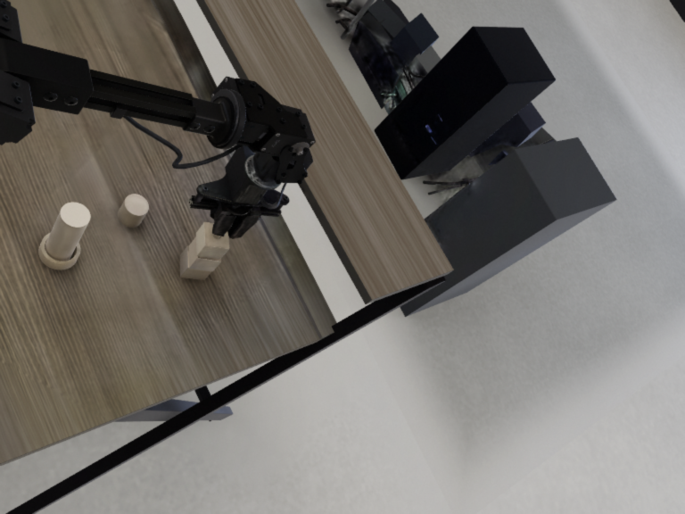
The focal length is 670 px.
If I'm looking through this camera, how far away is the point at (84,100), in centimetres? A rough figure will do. 47
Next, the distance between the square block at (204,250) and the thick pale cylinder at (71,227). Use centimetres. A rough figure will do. 14
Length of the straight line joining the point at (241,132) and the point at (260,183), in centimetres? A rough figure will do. 11
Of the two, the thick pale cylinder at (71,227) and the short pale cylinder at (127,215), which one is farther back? short pale cylinder
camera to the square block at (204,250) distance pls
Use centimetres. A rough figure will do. 75
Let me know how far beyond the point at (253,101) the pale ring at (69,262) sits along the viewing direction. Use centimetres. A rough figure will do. 15
